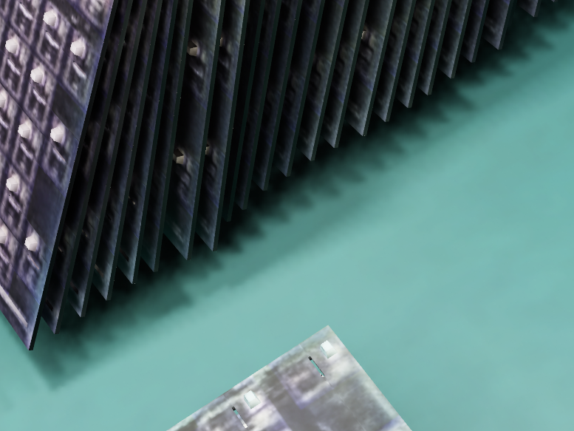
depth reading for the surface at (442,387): 51 centimeters
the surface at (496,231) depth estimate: 55 centimeters
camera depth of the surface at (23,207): 54 centimeters
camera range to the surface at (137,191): 53 centimeters
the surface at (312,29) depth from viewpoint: 53 centimeters
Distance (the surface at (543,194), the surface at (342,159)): 7 centimeters
